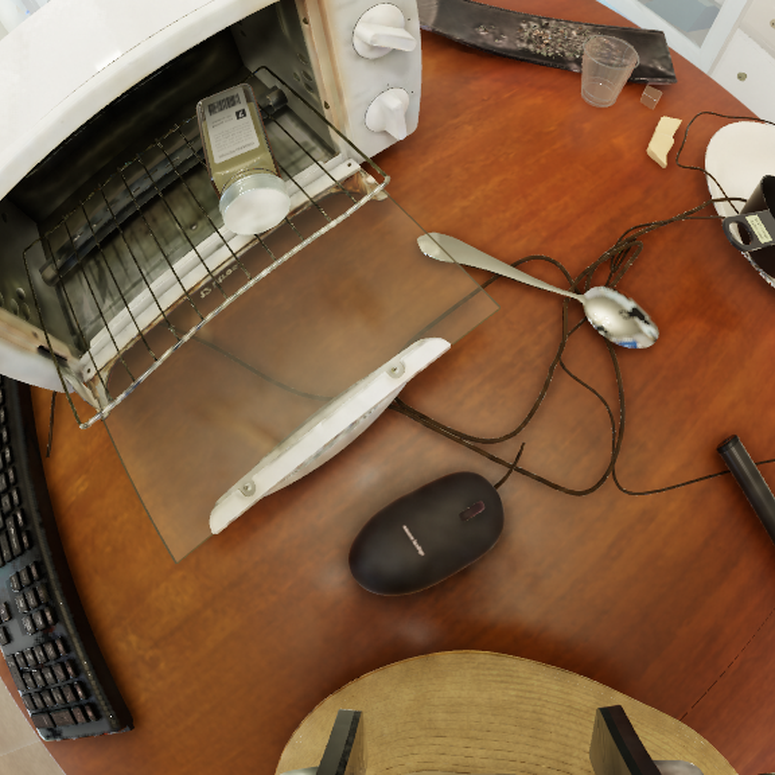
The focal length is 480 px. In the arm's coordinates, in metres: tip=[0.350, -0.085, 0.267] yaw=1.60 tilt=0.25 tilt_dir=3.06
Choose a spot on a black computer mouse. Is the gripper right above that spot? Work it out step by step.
Black computer mouse: at (416, 549)
Going straight down, the gripper lands at: (458, 606)
Error right in the image ~ -0.027 m
Error up in the image ~ 0.043 m
Image right, in the arm's axes = (cos(yaw), sin(yaw)) = (cos(1.60), sin(1.60)) = (-0.029, 1.000)
Image up, in the arm's axes = (-sin(yaw), cos(yaw)) = (-1.000, -0.029)
Move = error right * image right + error up * image up = -0.027 * (-0.029, 1.000) + 0.043 * (-1.000, -0.029) = (-0.042, -0.028) m
New position = tip + move = (0.350, -0.085) + (-0.042, -0.028) = (0.308, -0.113) m
Length of the move = sqrt((-0.042)**2 + (-0.028)**2) = 0.050 m
Lined up (within 0.02 m)? 0.050 >= 0.02, so no
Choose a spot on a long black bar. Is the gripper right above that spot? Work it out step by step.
Long black bar: at (735, 459)
Going straight down, the gripper lands at: (458, 606)
Error right in the image ~ 0.201 m
Error up in the image ~ 0.093 m
Image right, in the arm's axes = (cos(yaw), sin(yaw)) = (cos(1.60), sin(1.60)) = (-0.029, 1.000)
Image up, in the arm's axes = (-sin(yaw), cos(yaw)) = (-1.000, -0.029)
Move = error right * image right + error up * image up = 0.201 * (-0.029, 1.000) + 0.093 * (-1.000, -0.029) = (-0.099, 0.198) m
New position = tip + move = (0.350, -0.085) + (-0.099, 0.198) = (0.251, 0.113) m
Length of the move = sqrt((-0.099)**2 + 0.198**2) = 0.221 m
Lined up (within 0.02 m)? 0.221 >= 0.02, so no
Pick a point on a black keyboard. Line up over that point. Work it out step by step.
Black keyboard: at (41, 649)
Going straight down, the gripper lands at: (458, 606)
Error right in the image ~ -0.342 m
Error up in the image ~ -0.078 m
Image right, in the arm's axes = (cos(yaw), sin(yaw)) = (cos(1.60), sin(1.60)) = (-0.029, 1.000)
Image up, in the arm's axes = (-sin(yaw), cos(yaw)) = (-1.000, -0.029)
Move = error right * image right + error up * image up = -0.342 * (-0.029, 1.000) + (-0.078) * (-1.000, -0.029) = (0.088, -0.340) m
New position = tip + move = (0.350, -0.085) + (0.088, -0.340) = (0.438, -0.425) m
Length of the move = sqrt(0.088**2 + (-0.340)**2) = 0.351 m
Lined up before the move (within 0.02 m)? 0.351 >= 0.02, so no
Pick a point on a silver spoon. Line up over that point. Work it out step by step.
Silver spoon: at (627, 316)
Going straight down, the gripper lands at: (458, 606)
Error right in the image ~ 0.124 m
Error up in the image ~ 0.201 m
Image right, in the arm's axes = (cos(yaw), sin(yaw)) = (cos(1.60), sin(1.60)) = (-0.029, 1.000)
Image up, in the arm's axes = (-sin(yaw), cos(yaw)) = (-1.000, -0.029)
Move = error right * image right + error up * image up = 0.124 * (-0.029, 1.000) + 0.201 * (-1.000, -0.029) = (-0.205, 0.118) m
New position = tip + move = (0.350, -0.085) + (-0.205, 0.118) = (0.145, 0.033) m
Length of the move = sqrt((-0.205)**2 + 0.118**2) = 0.237 m
Lined up before the move (within 0.02 m)? 0.237 >= 0.02, so no
